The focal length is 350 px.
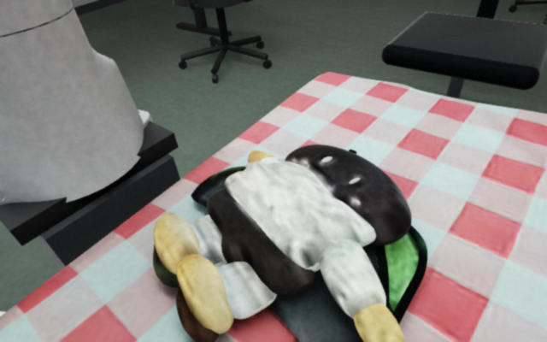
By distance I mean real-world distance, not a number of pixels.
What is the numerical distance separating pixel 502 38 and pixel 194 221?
1312mm

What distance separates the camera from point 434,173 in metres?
0.33

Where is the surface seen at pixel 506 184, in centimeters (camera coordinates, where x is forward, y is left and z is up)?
(30.8, -20.7, -1.2)

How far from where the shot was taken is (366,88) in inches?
18.20

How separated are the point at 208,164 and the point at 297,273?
0.18 m

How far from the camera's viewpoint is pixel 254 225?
234mm

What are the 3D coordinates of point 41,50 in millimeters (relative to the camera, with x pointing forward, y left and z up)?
(259, 173, 90)

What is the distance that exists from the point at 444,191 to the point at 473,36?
114.5cm

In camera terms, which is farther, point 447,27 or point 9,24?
point 447,27

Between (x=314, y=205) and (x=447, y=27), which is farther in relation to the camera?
(x=447, y=27)

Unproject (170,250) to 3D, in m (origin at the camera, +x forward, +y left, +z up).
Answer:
(0.230, 0.068, -0.052)

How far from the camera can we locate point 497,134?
0.36m

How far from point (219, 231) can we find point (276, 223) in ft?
0.15

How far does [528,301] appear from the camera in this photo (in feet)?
0.74

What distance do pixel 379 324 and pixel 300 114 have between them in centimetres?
28.0

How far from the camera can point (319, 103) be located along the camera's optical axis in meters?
0.44

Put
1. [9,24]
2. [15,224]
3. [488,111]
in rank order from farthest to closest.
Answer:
1. [488,111]
2. [15,224]
3. [9,24]

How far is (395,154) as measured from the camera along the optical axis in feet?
1.15

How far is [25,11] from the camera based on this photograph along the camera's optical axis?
24.3 cm

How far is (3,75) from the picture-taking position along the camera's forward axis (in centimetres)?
25.3

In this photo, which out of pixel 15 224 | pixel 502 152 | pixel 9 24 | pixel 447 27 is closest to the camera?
pixel 9 24

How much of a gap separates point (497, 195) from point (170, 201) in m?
0.29

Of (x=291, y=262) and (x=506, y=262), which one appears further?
(x=506, y=262)
